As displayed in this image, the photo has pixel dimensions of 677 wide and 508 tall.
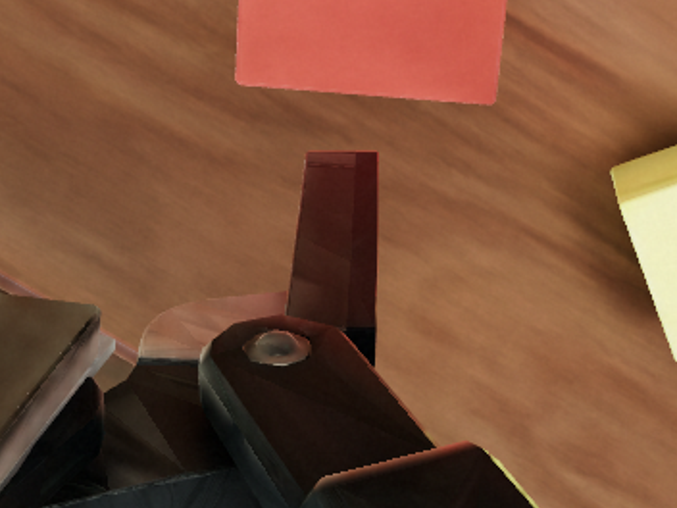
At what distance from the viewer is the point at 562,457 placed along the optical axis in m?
0.280

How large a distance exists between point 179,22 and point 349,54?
0.068 meters

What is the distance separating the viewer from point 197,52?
0.249 meters

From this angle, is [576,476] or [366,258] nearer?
[366,258]

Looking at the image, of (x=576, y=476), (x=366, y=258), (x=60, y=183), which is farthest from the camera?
(x=576, y=476)

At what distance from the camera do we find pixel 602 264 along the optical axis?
26.3 cm

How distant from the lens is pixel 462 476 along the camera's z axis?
0.102 metres

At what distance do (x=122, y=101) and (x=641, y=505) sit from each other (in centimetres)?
11.1

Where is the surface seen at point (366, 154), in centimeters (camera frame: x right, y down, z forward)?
(0.3, -1.0, 16.2)

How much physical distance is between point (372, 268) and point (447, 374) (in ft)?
0.439

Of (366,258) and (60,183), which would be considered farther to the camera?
(60,183)

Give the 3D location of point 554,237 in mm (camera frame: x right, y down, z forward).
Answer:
(34, -3, 261)

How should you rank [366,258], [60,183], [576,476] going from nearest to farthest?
[366,258] < [60,183] < [576,476]

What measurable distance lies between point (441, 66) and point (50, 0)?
8.3cm

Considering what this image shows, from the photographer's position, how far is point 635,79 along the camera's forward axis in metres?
0.249

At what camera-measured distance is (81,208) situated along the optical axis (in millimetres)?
262

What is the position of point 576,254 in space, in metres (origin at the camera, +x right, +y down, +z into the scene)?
(0.037, 0.000, 0.263)

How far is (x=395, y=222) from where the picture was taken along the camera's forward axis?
26.1 cm

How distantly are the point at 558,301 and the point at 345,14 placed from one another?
0.316 feet

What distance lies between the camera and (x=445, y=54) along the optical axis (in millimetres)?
185

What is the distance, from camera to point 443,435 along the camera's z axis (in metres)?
0.279
